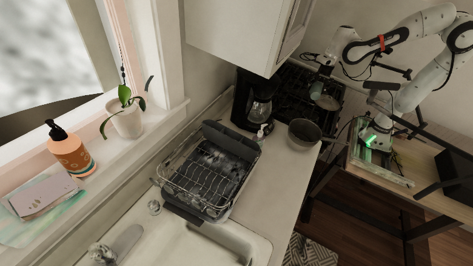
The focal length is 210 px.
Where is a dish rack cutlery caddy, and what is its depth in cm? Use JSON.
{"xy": [249, 146], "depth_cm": 96.6}
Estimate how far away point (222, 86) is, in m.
1.162
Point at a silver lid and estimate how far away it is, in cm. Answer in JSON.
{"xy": [332, 102], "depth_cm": 145.4}
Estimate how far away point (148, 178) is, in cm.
85.8
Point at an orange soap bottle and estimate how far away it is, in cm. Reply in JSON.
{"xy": [59, 139], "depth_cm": 46.8}
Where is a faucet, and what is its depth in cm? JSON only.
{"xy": [117, 252], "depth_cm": 67.3}
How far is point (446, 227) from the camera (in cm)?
156.9
